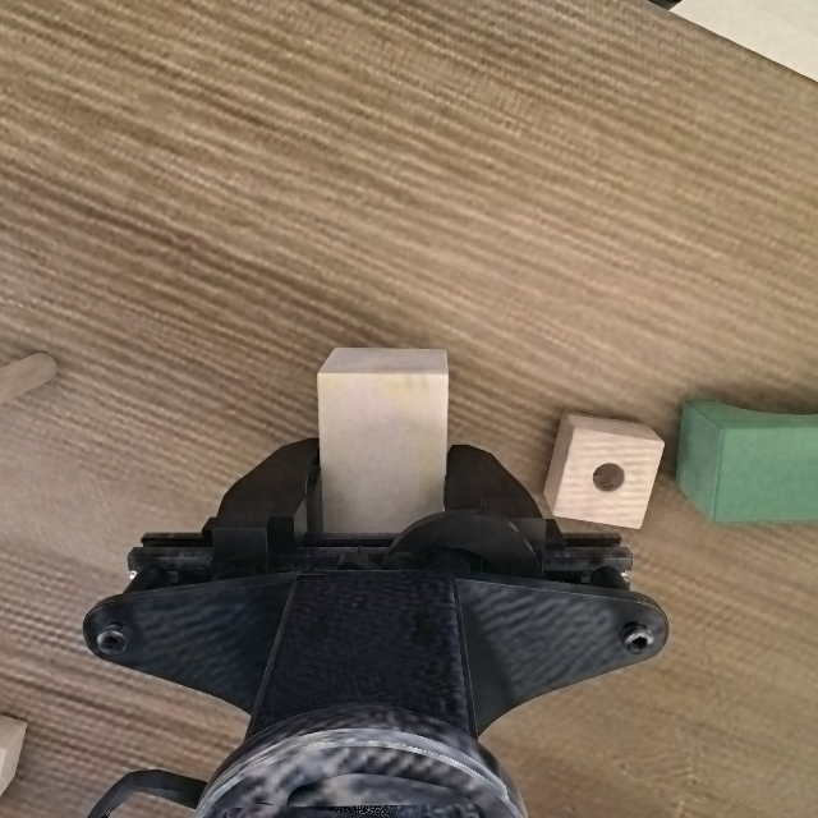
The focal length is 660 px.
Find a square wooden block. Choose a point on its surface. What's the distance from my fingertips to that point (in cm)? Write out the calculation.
Where the fingertips would meet: pixel (386, 482), depth ≈ 17.8 cm
Square wooden block: pixel (596, 464), depth ≈ 20.4 cm
Ahead = object depth − fingertip depth = 20.4 − 17.8 = 2.6 cm
Right of the fingertips ≈ 6.4 cm
Down from the fingertips ≈ -0.3 cm
Total distance = √(ahead² + right² + down²) = √(2.6² + 6.4² + (-0.3)²) = 6.9 cm
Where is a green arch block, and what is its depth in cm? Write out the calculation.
Pixel: (767, 463)
Edges: (747, 410), (747, 522)
Size in pixels = 522 − 410 = 112 px
Physical size ≈ 3.3 cm
Depth = focal length × physical size ÷ size in pixels = 660 × 3.3 ÷ 112 = 19.4 cm
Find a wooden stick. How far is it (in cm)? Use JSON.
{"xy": [46, 366], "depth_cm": 20.9}
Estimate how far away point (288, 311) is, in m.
0.208
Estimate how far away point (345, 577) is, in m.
0.113
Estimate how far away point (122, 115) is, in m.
0.192
